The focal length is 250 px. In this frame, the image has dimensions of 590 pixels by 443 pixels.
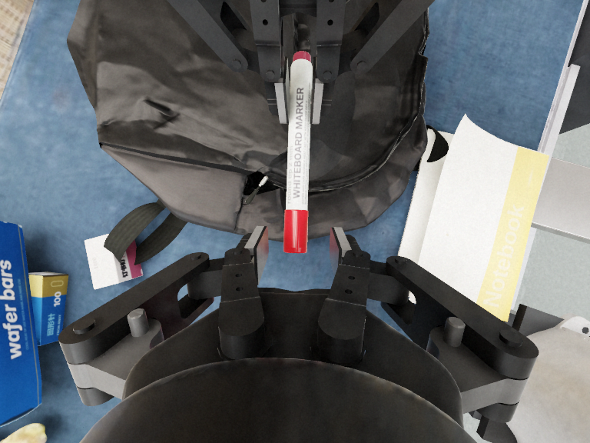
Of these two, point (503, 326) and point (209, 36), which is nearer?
point (503, 326)

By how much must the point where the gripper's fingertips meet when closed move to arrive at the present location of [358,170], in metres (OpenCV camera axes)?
(0.067, -0.070, 0.111)

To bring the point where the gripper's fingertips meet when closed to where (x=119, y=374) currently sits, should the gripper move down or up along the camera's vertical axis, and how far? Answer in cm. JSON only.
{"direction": "down", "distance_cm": 2.7}

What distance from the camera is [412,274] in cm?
10.2

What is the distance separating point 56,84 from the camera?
344 millimetres

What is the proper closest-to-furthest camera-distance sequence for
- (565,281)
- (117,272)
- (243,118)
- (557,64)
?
(243,118)
(117,272)
(557,64)
(565,281)

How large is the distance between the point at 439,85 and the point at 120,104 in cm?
38.0

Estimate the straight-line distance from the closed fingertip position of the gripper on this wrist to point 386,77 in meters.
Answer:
0.23

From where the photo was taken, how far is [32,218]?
0.34m

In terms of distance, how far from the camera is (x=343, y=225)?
282 mm

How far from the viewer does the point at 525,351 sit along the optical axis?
66 mm

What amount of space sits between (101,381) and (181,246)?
10.93 inches

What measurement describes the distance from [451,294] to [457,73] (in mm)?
356

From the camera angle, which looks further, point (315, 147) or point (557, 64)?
point (557, 64)

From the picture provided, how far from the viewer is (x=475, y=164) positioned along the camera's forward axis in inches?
11.41

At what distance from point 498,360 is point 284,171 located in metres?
0.23

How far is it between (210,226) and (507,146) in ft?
1.21

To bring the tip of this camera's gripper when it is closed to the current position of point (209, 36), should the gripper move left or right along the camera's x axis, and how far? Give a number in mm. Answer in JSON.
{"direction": "left", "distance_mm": 45}

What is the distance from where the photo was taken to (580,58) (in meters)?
0.34

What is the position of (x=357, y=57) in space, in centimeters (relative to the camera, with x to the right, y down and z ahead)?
(3.3, -8.6, 13.1)

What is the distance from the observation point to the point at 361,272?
0.310 ft

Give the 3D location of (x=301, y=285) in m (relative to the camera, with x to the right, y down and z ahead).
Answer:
(0.008, 0.083, 0.324)

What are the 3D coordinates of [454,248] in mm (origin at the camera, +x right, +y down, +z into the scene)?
(184, 31, 288)

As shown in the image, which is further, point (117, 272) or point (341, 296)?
point (117, 272)

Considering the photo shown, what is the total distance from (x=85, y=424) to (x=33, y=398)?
0.09m

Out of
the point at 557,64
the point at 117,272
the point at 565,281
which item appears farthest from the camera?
the point at 565,281

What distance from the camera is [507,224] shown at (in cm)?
30.6
